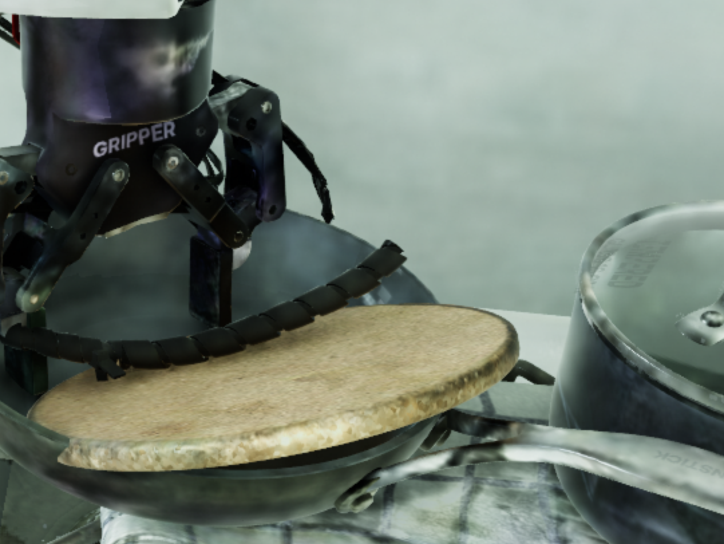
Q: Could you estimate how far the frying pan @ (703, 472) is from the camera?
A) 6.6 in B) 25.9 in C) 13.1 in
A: B) 25.9 in
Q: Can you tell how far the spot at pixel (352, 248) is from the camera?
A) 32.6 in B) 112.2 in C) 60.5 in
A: A) 32.6 in
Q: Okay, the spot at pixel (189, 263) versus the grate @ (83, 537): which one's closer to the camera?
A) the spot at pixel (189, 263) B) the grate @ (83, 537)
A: B) the grate @ (83, 537)
